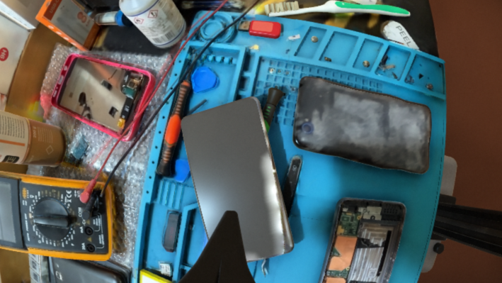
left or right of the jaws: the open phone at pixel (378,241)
right
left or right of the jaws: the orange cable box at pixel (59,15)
left
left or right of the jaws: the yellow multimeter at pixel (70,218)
left
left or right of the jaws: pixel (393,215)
right
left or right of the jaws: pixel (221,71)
left
